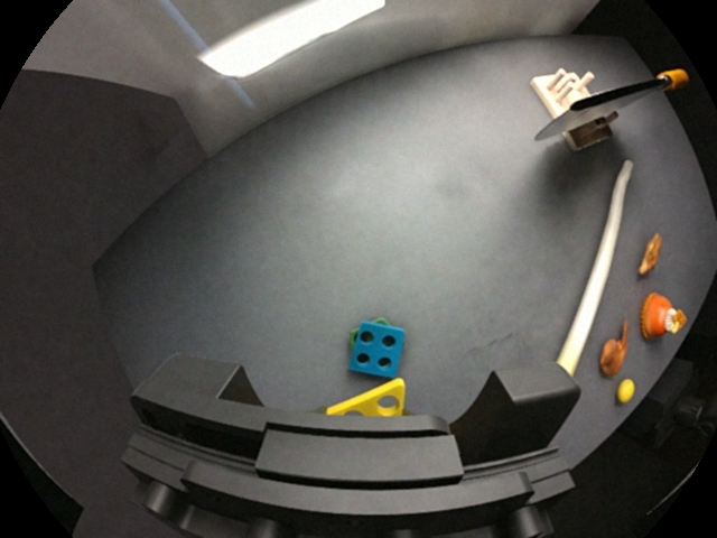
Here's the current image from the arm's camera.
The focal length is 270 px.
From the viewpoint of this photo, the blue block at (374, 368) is 22cm away.
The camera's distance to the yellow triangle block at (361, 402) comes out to 14cm.
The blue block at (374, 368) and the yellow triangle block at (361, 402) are 9cm apart.
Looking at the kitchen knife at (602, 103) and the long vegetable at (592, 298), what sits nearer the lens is the kitchen knife.
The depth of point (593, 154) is 24cm.
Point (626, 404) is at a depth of 22cm.
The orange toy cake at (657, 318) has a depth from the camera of 20cm.
